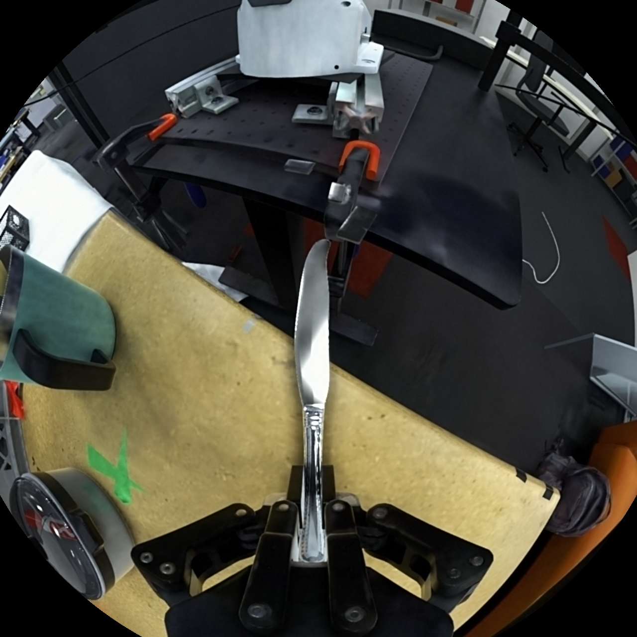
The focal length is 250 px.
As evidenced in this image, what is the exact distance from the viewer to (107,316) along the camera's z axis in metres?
0.154

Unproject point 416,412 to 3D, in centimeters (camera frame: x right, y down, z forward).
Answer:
(36.2, 34.6, 83.4)

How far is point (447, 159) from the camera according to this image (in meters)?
0.215

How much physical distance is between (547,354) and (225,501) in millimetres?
1432

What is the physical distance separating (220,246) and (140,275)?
2.973ft

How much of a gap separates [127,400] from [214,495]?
3.94 inches

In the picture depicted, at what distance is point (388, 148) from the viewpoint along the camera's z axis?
195 millimetres

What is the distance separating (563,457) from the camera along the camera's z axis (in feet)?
2.125

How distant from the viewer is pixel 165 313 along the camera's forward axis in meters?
0.170

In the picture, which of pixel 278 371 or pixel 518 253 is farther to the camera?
pixel 518 253

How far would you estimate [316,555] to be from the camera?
4.42 inches

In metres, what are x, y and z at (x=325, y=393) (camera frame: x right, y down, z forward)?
(0.004, 0.045, 0.145)

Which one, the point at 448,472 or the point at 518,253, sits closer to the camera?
the point at 448,472

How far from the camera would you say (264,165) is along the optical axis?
0.202 m

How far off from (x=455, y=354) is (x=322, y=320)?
91.9cm

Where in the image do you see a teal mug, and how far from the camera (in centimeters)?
(39, 309), 8.3 centimeters

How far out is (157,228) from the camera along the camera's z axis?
37.57 inches

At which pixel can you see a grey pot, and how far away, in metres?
(99,495), 0.116 metres

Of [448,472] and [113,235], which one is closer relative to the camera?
[448,472]
